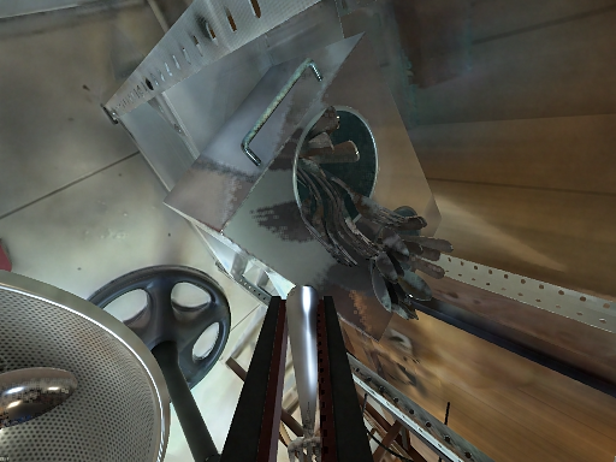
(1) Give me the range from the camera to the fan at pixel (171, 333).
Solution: 73.4 cm.
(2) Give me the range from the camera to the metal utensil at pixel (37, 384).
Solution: 19.2 cm.
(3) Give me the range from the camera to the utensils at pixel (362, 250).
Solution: 27.3 cm.
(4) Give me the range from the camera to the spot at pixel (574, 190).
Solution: 36.2 cm.
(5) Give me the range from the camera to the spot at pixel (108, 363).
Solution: 20.1 cm.
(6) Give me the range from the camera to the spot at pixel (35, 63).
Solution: 51.2 cm.
